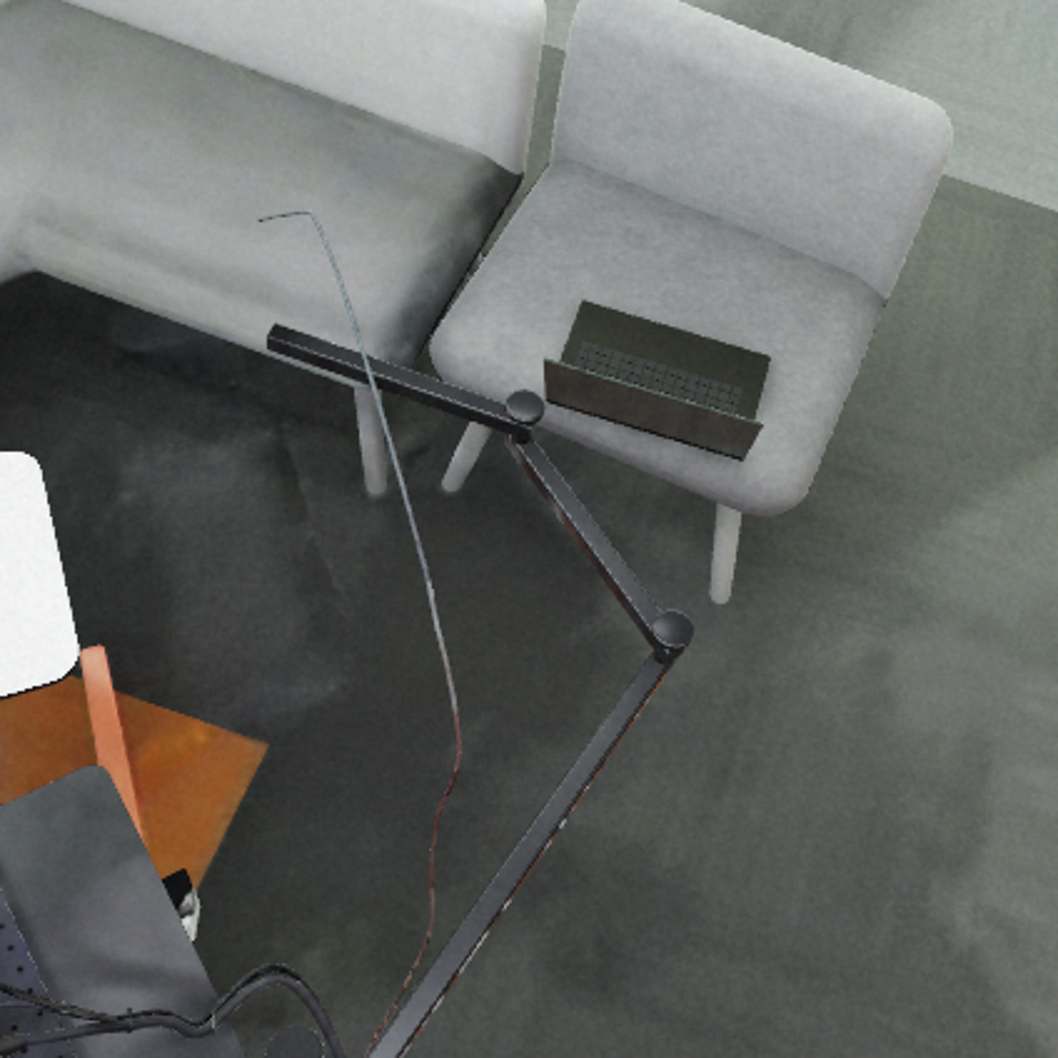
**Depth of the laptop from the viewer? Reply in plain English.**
That's 2.13 m.

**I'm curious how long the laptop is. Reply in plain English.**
It measures roughly 0.34 m.

